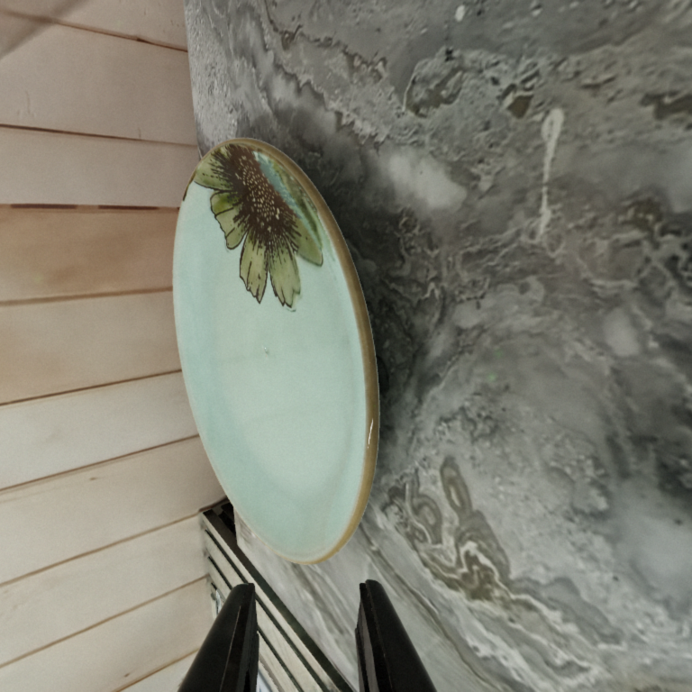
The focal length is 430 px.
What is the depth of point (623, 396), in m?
0.098
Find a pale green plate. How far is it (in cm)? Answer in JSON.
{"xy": [262, 274], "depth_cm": 21.5}
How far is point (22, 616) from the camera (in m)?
0.347
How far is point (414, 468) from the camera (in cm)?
15.9
